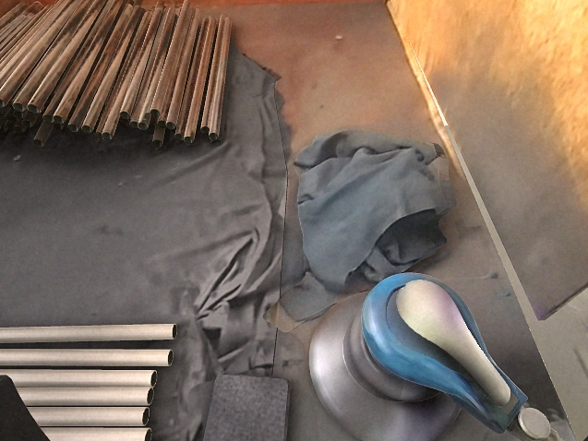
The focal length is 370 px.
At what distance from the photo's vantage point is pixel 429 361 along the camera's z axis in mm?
221

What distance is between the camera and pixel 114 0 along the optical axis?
0.630 metres

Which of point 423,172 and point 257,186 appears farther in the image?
point 257,186

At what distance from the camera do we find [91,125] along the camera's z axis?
1.448 ft

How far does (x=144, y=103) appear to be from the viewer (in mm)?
483

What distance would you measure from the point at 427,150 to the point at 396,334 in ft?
0.770

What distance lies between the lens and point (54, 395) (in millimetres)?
280

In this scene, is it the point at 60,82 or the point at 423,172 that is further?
the point at 60,82

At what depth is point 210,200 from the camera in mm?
420

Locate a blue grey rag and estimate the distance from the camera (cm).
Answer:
(366, 199), 35.8 cm

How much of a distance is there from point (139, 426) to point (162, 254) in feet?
0.513

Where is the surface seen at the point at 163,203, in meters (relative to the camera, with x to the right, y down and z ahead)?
(-0.147, -0.019, 0.419)

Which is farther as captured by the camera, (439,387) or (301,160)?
(301,160)

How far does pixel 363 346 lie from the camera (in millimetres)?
273

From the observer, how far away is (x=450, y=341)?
0.707ft

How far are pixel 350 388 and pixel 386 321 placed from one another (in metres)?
0.074

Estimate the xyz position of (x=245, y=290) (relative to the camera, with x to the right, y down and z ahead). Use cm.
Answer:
(-4.6, 6.5, 34.7)

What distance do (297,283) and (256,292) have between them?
4.0 centimetres
